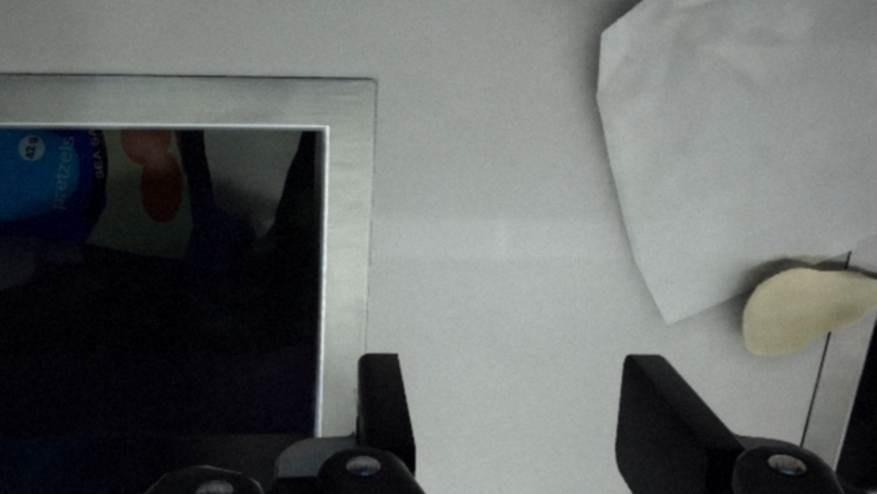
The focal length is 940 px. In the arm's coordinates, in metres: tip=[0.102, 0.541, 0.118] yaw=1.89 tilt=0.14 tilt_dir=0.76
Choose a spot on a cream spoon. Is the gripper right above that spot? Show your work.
Cream spoon: at (823, 296)
Spot straight below the gripper: (392, 138)
Gap right in the picture ≈ 0.167 m
Gap up in the picture ≈ -0.063 m
Picture right, in the arm's axes = (cos(yaw), sin(yaw)) = (cos(1.89), sin(1.89)) = (-0.314, 0.949)
Picture up, in the arm's axes = (-sin(yaw), cos(yaw)) = (-0.949, -0.314)
Move = gap right * picture right + gap up * picture up = 0.167 * (-0.314, 0.949) + (-0.063) * (-0.949, -0.314) = (0.007, 0.178) m
Target = tip + move = (0.102, 0.541) + (0.007, 0.178) = (0.109, 0.719) m
Length of the move = sqrt(0.007^2 + 0.178^2) = 0.178 m
Lined up (within 0.02 m)? 0.178 >= 0.02, so no
